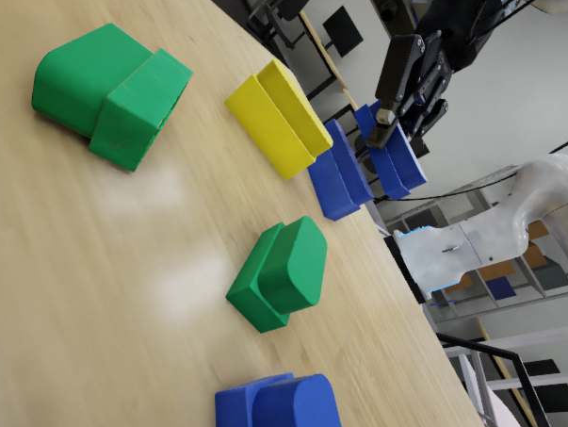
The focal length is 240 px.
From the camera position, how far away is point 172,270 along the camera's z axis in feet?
0.38

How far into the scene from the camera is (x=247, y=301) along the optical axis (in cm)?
12.6

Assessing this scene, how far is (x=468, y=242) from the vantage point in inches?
20.55

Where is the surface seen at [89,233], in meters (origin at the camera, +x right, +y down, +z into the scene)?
(-0.074, 0.007, 0.095)

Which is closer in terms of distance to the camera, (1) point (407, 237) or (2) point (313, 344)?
(2) point (313, 344)

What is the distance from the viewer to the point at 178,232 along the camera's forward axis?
12.6 cm

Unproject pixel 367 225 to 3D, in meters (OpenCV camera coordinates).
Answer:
(0.158, 0.022, 0.452)

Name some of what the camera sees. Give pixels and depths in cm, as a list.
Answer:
- large blue block (342, 189): 28.6 cm
- yellow block (272, 106): 21.7 cm
- green block (275, 273): 12.0 cm
- long blue block (391, 162): 26.5 cm

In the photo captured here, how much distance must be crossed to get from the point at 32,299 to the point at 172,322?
0.04 meters

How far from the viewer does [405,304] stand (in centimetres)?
40.9

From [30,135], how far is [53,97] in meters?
0.02

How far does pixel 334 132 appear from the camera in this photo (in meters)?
0.31

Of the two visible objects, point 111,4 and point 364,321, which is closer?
point 111,4

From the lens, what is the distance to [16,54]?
0.10 meters

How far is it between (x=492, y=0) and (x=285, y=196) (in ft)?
0.91

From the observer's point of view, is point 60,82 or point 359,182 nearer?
point 60,82

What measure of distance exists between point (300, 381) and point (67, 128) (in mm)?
140

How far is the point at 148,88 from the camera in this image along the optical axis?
107 mm
